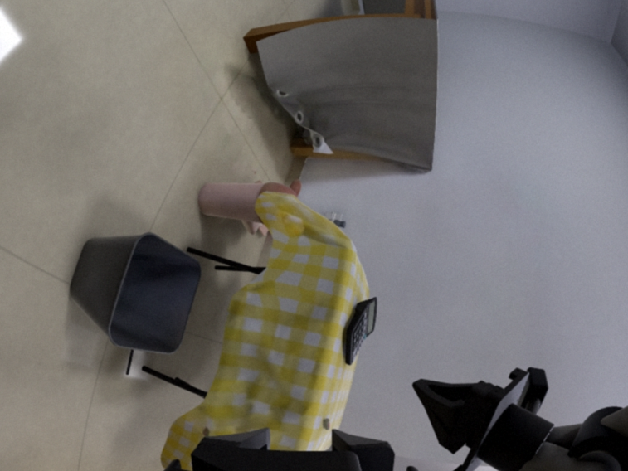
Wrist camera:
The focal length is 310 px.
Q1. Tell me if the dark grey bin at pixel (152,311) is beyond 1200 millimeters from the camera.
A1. No

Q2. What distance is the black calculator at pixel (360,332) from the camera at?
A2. ~691 millimeters

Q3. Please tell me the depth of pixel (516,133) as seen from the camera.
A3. ~1467 millimeters

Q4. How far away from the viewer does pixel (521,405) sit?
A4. ~236 millimeters

